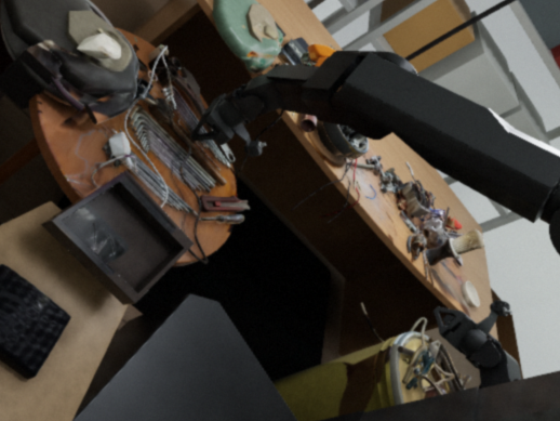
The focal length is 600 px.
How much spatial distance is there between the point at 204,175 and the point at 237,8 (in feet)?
1.18

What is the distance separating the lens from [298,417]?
153.1 cm

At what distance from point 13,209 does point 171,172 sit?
0.40 metres

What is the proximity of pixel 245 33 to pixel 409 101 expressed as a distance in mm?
493

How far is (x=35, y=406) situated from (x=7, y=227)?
0.875 feet

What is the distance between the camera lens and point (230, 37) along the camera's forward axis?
1.21 meters

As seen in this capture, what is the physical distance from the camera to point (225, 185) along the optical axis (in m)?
1.29

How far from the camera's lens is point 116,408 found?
100.8 centimetres

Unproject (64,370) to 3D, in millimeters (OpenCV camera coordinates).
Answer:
(-320, 238, 867)

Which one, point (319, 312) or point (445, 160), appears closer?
point (445, 160)

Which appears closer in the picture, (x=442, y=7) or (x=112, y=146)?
(x=112, y=146)

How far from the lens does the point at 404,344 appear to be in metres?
1.50

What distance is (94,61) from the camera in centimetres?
98.8

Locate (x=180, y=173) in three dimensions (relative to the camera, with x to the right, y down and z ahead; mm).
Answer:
(-200, -73, 1177)

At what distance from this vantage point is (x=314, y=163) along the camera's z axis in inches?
77.67

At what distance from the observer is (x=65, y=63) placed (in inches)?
37.79

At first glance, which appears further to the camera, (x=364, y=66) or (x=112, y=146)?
(x=112, y=146)
